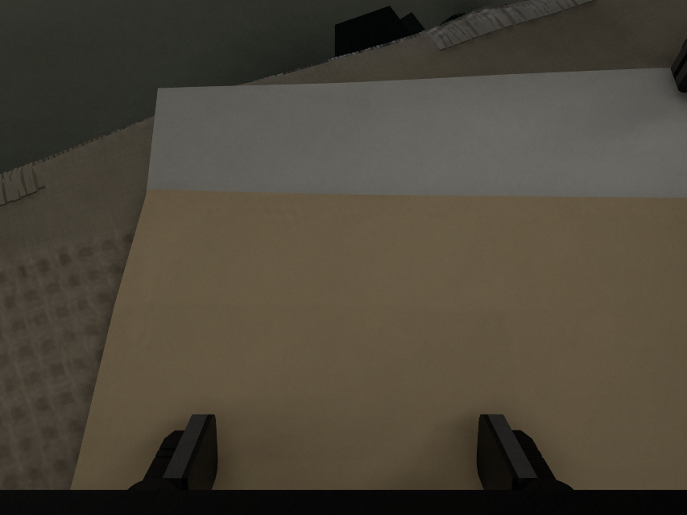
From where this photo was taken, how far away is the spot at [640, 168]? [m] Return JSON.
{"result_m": 0.266}

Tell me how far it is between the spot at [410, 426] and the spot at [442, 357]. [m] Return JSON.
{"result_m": 0.027}

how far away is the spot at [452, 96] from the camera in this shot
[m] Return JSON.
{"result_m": 0.287}

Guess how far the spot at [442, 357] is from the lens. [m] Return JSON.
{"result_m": 0.216}

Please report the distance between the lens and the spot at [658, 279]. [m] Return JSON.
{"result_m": 0.234}

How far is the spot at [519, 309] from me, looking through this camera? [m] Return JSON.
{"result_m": 0.225}

